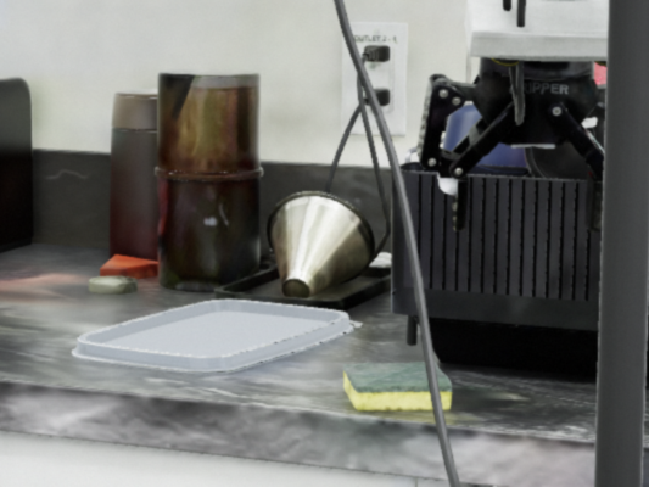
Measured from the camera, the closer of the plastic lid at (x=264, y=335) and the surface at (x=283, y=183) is the plastic lid at (x=264, y=335).
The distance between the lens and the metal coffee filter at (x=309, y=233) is 1.65 metres.
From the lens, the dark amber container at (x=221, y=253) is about 1.70 metres away.
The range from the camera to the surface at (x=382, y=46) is 1.82 metres.
